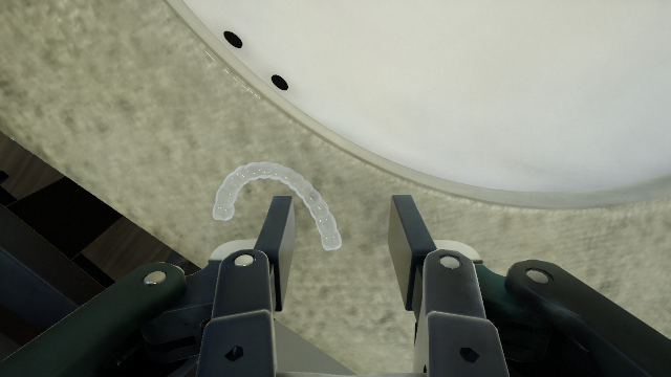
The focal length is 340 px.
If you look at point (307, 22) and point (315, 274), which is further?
point (307, 22)

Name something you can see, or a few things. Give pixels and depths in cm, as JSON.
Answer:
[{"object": "clear mouth guard", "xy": [330, 233], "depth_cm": 17.0}]

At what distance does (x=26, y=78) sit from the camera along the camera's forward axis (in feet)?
0.48

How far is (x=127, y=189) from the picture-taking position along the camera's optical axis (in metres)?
0.17

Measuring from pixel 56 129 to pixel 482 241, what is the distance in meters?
0.21

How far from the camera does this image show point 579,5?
24.2cm

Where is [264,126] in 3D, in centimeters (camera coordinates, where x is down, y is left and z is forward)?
(-2.8, 3.2, 15.5)

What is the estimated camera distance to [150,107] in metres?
0.15

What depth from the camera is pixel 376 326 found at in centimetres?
20.5

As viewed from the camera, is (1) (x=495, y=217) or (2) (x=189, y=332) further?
(1) (x=495, y=217)

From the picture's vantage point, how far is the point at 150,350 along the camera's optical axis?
3.12 inches

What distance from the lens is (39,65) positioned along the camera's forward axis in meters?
0.15

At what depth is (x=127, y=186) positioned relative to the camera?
169mm

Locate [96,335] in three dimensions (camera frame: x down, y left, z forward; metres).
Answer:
(0.027, 0.044, 0.062)

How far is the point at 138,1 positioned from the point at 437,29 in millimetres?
191

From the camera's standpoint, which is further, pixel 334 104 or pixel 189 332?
pixel 334 104

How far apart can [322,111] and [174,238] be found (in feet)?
0.35

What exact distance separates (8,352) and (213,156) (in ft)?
0.59
